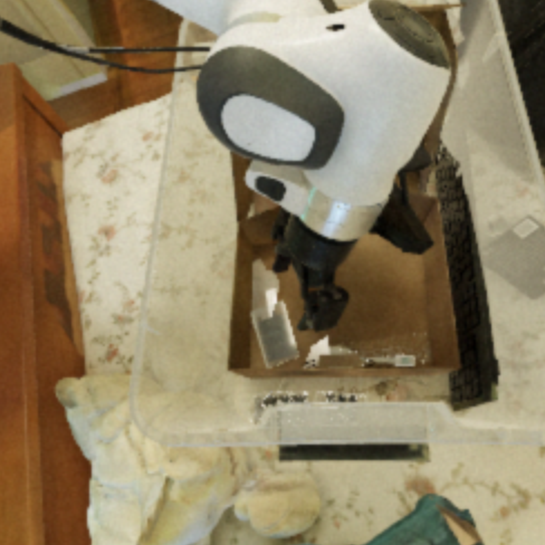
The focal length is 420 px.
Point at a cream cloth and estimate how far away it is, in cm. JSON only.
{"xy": [184, 503], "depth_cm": 46.5}
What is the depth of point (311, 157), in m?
0.313
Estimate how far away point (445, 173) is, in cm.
65.5
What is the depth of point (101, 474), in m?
0.509
